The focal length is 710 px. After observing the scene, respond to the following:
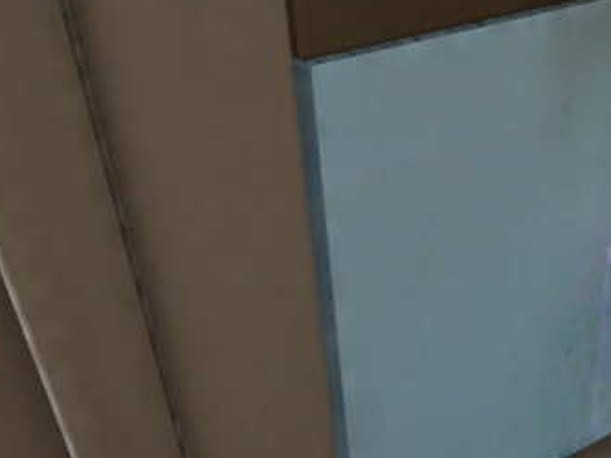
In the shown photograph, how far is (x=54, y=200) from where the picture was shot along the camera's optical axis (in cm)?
8.9

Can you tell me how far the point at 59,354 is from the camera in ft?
0.324

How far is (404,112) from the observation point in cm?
11.1

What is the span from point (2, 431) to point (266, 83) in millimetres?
73

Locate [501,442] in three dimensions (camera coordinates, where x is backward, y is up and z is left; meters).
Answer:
(-0.160, -0.049, -0.045)

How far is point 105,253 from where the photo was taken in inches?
3.74

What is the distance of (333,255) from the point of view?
0.117m

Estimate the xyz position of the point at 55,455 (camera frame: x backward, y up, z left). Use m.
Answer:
(-0.125, -0.040, 0.044)

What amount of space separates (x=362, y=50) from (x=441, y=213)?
1.33 inches

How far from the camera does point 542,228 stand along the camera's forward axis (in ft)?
0.443

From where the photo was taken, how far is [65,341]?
98 mm

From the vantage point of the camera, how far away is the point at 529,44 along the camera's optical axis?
115 millimetres

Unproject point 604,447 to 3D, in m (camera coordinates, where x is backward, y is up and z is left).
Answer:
(-0.179, -0.056, -0.077)

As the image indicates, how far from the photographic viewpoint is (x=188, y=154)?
0.321 ft
